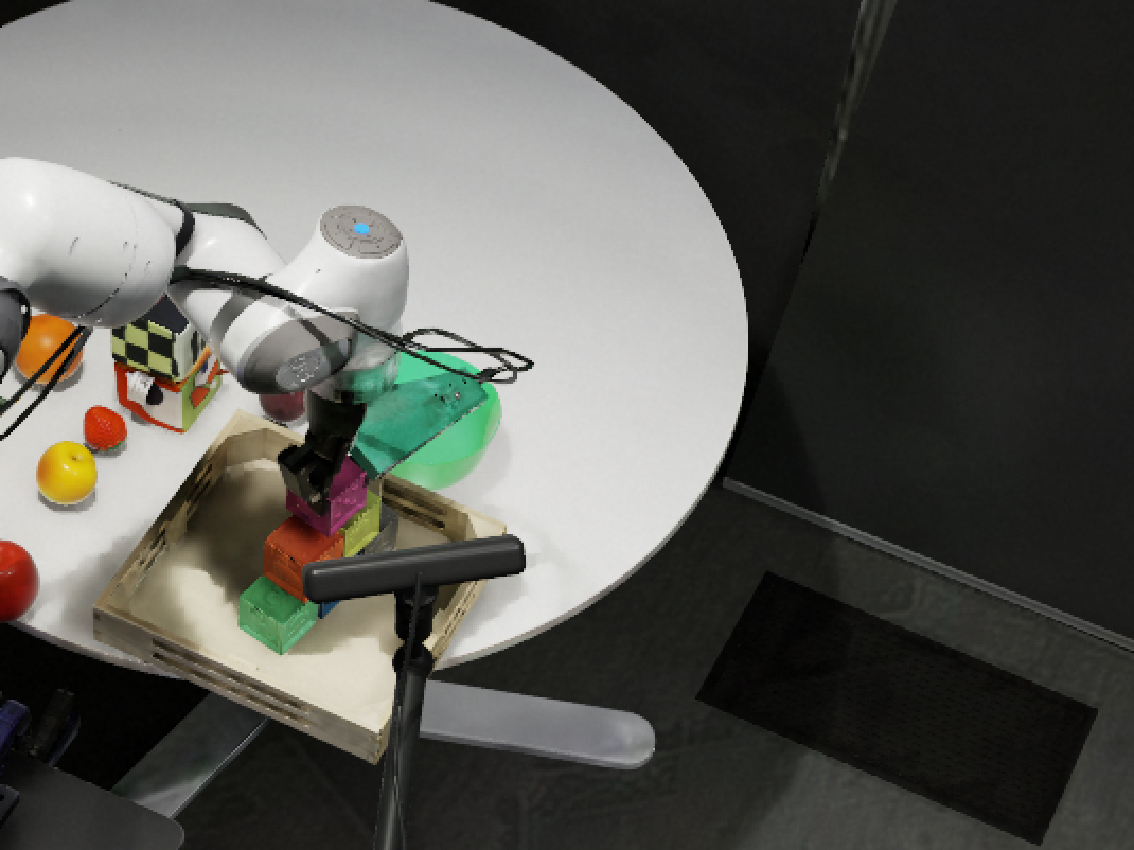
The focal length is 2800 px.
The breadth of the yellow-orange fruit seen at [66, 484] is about 0.06 m.
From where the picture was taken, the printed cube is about 2.81 m away.
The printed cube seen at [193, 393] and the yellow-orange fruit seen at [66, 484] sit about 0.17 m from each other.
